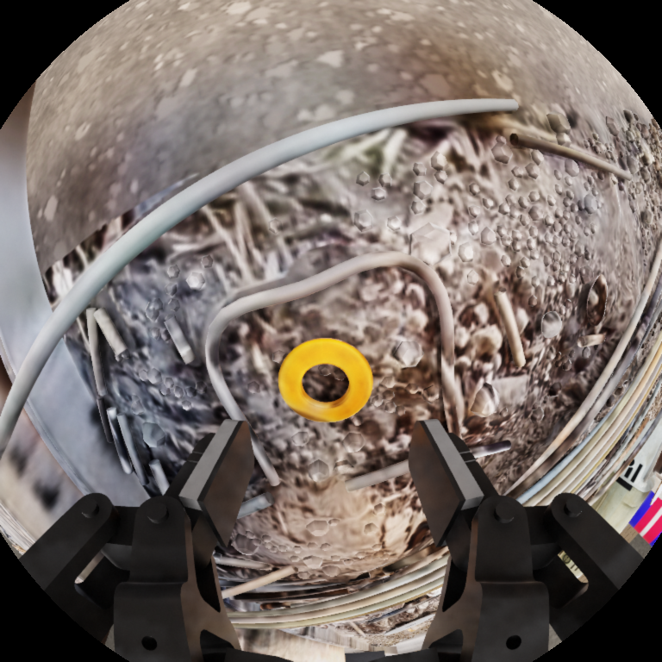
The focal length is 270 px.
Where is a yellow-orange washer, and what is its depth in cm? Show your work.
Location: (313, 352)
Opposite edges: (278, 380), (373, 380)
Apparent size = 373 − 278 = 95 px
True size ≈ 4.0 cm
Depth = focal length × true size ÷ apparent size = 270 × 4.0 ÷ 95 = 11.4 cm
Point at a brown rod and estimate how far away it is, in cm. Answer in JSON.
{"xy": [517, 141], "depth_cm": 8.2}
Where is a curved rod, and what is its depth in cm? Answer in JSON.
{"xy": [152, 222], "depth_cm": 4.9}
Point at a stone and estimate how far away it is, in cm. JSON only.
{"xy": [552, 328], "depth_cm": 10.6}
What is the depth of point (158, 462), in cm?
11.8
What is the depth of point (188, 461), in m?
0.06
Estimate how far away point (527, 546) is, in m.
0.03
